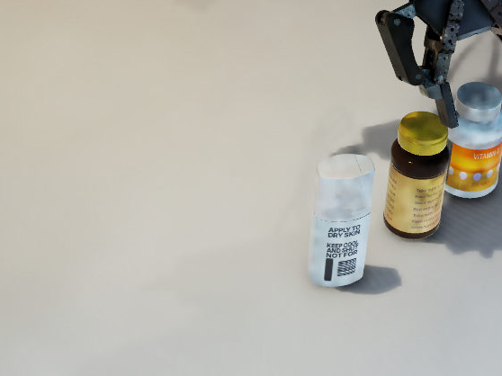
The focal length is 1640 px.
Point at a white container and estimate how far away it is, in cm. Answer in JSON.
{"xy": [327, 248], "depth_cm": 131.4}
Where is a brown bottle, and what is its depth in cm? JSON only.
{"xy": [409, 189], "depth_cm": 135.8}
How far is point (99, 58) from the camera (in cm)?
153.8
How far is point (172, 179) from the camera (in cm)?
142.1
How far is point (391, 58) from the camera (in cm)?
128.1
